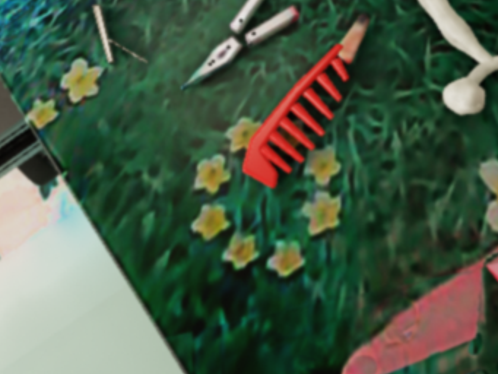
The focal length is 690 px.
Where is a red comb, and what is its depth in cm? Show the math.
Position in the image: (254, 152)
Edges: (295, 85), (333, 116)
Apparent size = √((333 − 295)² + (116 − 85)²) = 49 px
Real size ≈ 4.3 cm
Depth = focal length × real size ÷ apparent size = 690 × 4.3 ÷ 49 = 60.6 cm
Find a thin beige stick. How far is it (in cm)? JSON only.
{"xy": [105, 46], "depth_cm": 63.5}
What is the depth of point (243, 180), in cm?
59.6
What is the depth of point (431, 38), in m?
0.599
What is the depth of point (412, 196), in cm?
57.2
